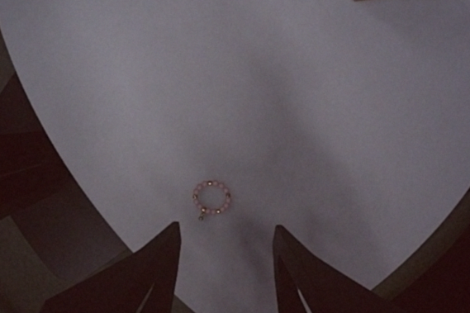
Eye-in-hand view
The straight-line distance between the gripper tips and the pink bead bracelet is 2.2 inches.
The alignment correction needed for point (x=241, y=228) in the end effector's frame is 0.4 inches to the right and 1.6 inches down.
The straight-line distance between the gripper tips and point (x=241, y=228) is 2.5 inches.
